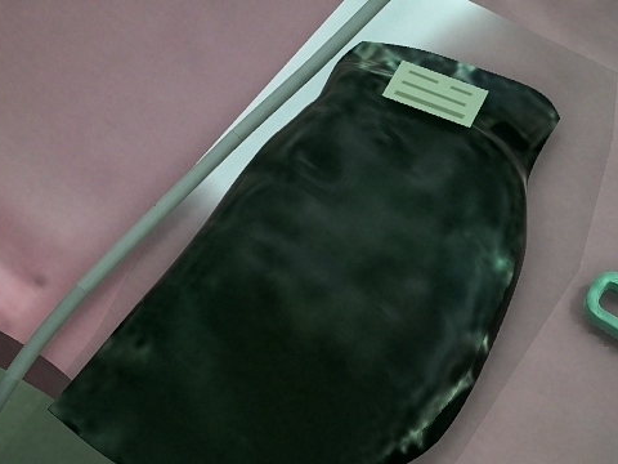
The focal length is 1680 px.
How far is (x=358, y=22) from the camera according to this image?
0.657 metres

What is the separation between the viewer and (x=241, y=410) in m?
0.589

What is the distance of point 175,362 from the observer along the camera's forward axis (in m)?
0.597

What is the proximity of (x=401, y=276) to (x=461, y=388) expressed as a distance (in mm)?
45

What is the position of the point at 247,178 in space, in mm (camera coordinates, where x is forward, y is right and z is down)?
(623, -23, -20)

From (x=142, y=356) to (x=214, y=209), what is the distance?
0.065 m

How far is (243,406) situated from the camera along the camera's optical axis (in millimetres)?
589

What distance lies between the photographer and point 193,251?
0.611 meters

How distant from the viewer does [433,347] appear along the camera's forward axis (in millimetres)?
588

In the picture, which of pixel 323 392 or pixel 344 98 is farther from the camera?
pixel 344 98

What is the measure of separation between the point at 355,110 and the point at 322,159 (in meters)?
0.024

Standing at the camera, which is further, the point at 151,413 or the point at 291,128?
the point at 291,128

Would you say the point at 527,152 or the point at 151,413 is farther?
the point at 527,152

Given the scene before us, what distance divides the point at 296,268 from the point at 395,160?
57 mm

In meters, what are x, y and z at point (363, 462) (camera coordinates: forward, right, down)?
(0.579, 0.019, 0.079)

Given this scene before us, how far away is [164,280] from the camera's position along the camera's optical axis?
610 mm

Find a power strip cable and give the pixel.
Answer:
(61, 313)

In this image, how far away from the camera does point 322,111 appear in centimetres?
63.0
